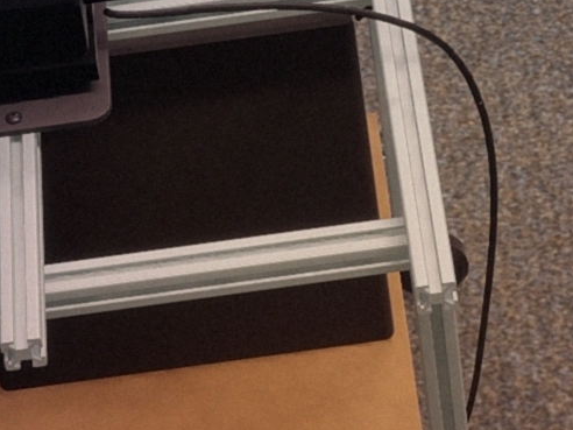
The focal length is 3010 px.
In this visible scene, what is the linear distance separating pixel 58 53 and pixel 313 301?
0.367m

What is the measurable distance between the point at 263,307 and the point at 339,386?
0.069m

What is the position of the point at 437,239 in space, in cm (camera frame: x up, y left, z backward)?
(-1.2, -7.2, -144.1)

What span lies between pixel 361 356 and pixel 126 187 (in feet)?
0.673

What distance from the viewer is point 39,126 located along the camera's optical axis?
152.2cm

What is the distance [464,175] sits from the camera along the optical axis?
2.197 metres

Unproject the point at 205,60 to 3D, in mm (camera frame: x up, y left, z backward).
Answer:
(86, 45, -1683)

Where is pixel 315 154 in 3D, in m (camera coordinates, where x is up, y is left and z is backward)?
(0.035, -0.016, -1.741)

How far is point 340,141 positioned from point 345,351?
17.9cm

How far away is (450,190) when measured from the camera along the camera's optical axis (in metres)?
2.188

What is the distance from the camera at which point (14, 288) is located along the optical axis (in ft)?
4.784

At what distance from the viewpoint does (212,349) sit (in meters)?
1.853

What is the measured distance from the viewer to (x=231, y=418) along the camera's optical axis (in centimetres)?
183.5

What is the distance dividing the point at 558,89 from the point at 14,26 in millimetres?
822

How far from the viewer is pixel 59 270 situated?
1.486 m

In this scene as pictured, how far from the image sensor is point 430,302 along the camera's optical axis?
1.430m

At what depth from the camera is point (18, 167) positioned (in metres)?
1.517

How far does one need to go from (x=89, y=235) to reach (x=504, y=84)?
22.43 inches
